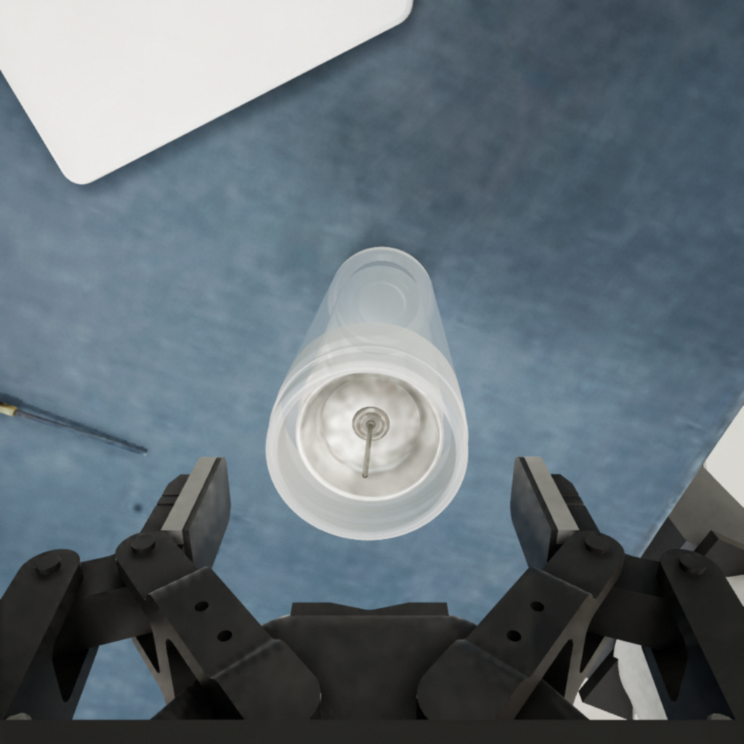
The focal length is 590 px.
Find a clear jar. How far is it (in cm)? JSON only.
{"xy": [346, 329], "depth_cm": 19.1}
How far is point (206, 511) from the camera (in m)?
0.15
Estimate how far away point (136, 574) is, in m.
0.12
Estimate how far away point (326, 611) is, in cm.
11.7
